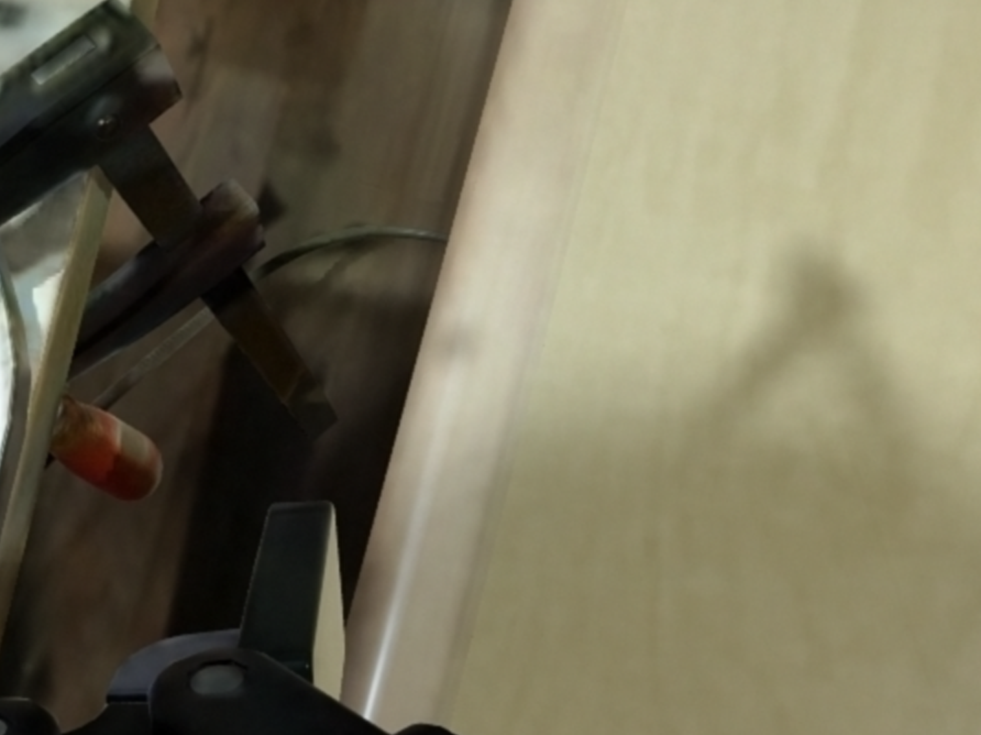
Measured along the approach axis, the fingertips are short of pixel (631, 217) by 16.4 centimeters.
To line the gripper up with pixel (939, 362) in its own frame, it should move 9.0 centimeters to the right and 2.5 centimeters down.
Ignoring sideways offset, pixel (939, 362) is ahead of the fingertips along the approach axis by 14.1 centimeters.
